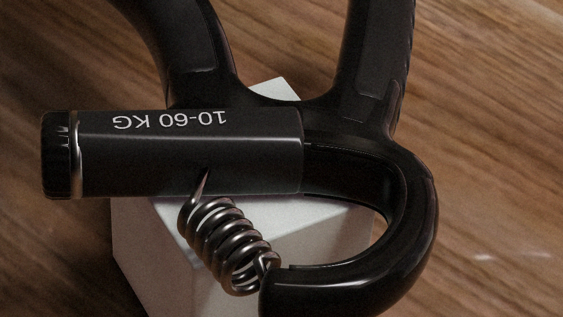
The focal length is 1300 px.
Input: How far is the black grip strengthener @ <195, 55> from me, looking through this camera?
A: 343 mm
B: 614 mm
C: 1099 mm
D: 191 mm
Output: A
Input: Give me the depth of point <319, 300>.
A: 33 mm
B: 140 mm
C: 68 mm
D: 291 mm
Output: D
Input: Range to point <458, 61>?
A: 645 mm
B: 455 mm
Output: B
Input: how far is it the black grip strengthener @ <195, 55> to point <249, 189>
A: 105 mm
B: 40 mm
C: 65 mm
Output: B
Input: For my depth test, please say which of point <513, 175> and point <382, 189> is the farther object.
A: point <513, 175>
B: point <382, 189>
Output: A
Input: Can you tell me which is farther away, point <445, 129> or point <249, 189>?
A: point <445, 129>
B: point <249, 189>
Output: A
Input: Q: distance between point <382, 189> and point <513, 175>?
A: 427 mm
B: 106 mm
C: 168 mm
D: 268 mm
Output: B
